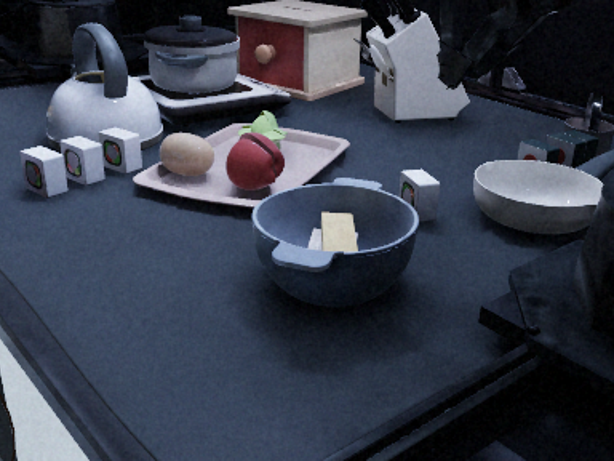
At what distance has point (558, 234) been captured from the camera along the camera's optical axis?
60.2 cm

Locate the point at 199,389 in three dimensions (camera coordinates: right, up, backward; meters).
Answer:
(-0.061, -0.091, -0.402)

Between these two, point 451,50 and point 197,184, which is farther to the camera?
point 197,184

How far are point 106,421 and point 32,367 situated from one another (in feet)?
0.272

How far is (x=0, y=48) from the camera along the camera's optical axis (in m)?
1.060

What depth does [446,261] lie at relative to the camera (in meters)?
0.551

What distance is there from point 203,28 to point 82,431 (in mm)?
607

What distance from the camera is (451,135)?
2.798 feet

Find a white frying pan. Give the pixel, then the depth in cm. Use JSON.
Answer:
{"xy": [526, 189], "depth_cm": 67.6}

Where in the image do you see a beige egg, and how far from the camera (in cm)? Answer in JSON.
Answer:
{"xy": [197, 154], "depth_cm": 66.9}

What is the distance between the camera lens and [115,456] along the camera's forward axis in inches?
13.97

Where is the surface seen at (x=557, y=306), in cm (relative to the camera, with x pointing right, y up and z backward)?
(15.9, -4.8, -43.7)

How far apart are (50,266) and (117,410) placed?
0.600 ft

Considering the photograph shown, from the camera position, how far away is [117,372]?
0.415 meters

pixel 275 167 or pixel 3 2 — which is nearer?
pixel 275 167

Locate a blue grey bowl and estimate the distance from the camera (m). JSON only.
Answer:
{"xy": [352, 282], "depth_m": 0.456}

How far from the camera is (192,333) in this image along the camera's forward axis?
45.3 cm

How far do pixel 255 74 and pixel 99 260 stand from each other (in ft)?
1.802

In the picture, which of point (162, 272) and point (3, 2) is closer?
point (162, 272)

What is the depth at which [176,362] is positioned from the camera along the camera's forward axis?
0.425 m
